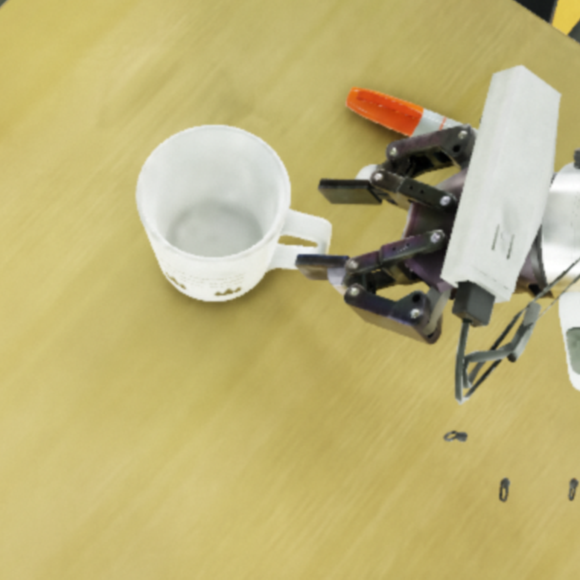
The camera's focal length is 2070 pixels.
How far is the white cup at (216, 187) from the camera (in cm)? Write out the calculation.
Real size ~ 10.7 cm
Endpoints: (187, 129), (261, 277)
Apparent size = sqrt((261 - 187)**2 + (277 - 129)**2) = 165 px
Distance = focal length * real size / apparent size = 2070 * 10.7 / 165 = 134.2 cm
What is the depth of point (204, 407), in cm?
130.9
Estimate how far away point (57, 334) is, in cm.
132.8
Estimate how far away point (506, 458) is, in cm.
130.0
